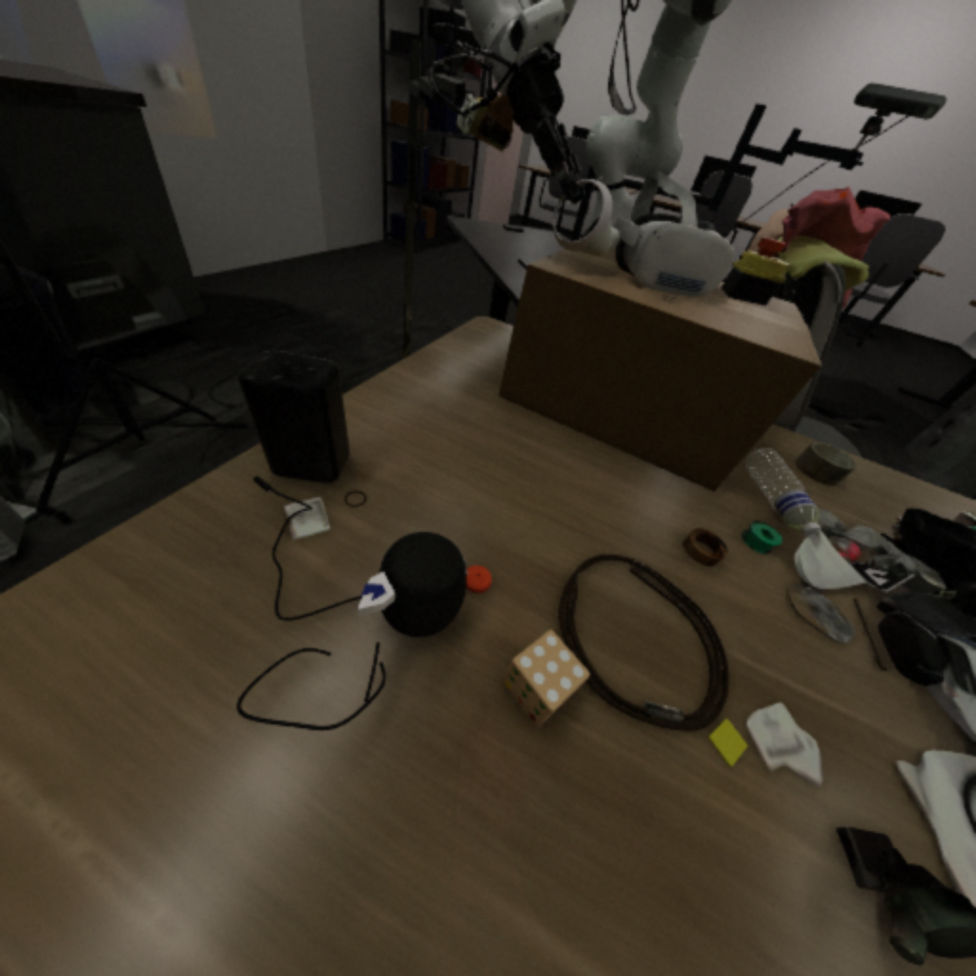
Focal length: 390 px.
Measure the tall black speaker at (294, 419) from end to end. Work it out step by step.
True size ≈ 17.3 cm
Endpoints: (286, 352), (302, 479)
Size in the image = sqrt((302 - 286)^2 + (479 - 352)^2) = 128 px
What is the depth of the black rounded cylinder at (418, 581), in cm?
39.4
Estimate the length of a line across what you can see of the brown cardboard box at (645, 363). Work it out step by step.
True size ≈ 46.4 cm
Endpoints: (514, 323), (786, 407)
Size in the image = sqrt((786 - 514)^2 + (407 - 323)^2) = 285 px
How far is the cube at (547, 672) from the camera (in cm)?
40.6
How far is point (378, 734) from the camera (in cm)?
36.4
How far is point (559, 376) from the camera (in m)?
0.739
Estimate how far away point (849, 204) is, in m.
0.752
